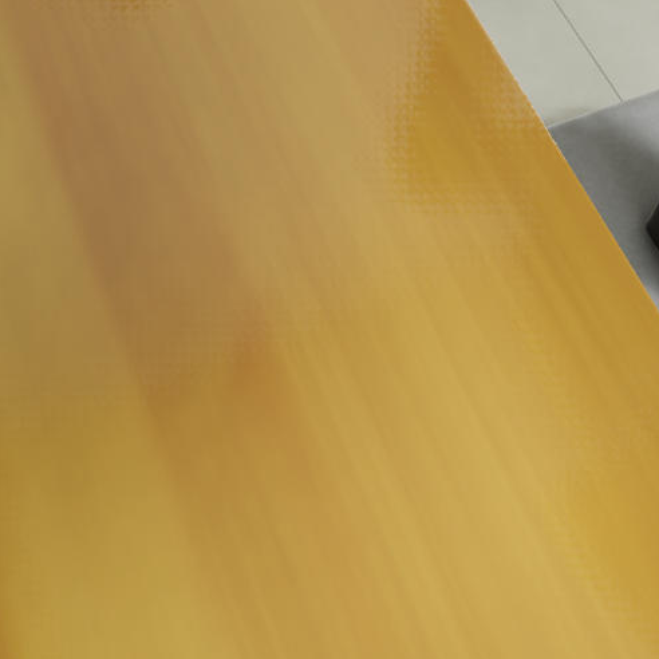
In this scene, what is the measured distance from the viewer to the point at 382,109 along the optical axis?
0.314 meters

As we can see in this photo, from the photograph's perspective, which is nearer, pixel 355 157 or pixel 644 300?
pixel 644 300

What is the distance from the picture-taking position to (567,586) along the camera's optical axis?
24.8 cm

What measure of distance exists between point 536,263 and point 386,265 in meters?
0.045

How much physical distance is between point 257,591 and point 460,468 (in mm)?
64

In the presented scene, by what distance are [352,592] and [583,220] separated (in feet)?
0.442

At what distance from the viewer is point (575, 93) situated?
1.263m

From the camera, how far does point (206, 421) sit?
0.875 ft

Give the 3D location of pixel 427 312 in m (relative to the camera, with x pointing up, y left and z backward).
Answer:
(0.005, -0.029, -0.282)

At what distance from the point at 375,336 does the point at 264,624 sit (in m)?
0.087

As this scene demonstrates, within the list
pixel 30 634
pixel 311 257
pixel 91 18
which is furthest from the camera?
pixel 91 18

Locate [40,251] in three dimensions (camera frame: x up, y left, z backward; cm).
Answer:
(2.4, 8.7, -29.0)

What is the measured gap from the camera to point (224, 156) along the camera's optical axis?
0.306 m

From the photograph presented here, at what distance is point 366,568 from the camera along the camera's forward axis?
0.249 m

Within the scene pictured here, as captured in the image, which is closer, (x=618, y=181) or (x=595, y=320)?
(x=595, y=320)

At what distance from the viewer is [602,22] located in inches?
51.79

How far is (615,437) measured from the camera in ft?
0.871

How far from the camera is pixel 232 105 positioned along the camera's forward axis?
314 millimetres

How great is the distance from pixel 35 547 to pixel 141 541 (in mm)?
28

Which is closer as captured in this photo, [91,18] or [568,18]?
[91,18]

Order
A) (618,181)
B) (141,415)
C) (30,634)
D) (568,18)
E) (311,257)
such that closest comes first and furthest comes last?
(30,634) → (141,415) → (311,257) → (618,181) → (568,18)

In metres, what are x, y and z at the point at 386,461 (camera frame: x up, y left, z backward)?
(-0.036, -0.016, -0.262)

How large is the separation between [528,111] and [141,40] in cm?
13.1
